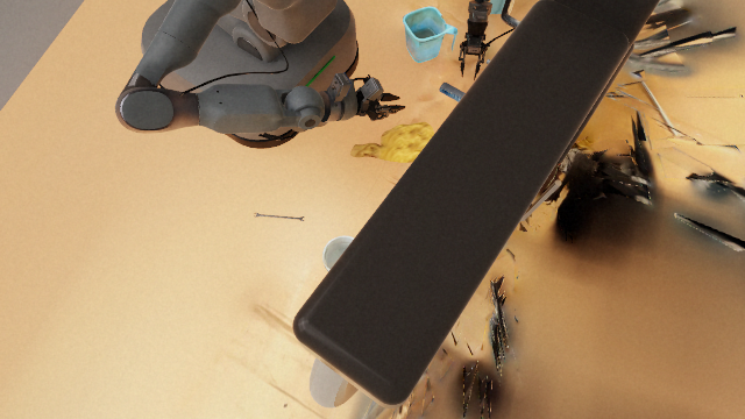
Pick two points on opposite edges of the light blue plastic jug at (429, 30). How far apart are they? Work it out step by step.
True size: about 17.3 cm
Opposite edges: (422, 8), (437, 55)
Size in pixels = sqrt((437 - 422)^2 + (55 - 8)^2) = 49 px
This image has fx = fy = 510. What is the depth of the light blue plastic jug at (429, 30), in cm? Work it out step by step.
Depth = focal length * true size / size in pixels = 510 * 17.3 / 49 = 180.1 cm
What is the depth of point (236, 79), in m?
1.55
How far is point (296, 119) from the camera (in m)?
1.18
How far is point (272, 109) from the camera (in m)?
1.14
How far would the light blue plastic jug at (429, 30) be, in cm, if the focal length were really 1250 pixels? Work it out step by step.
Depth = focal length * true size / size in pixels = 1250 * 17.3 / 49 = 441.3 cm
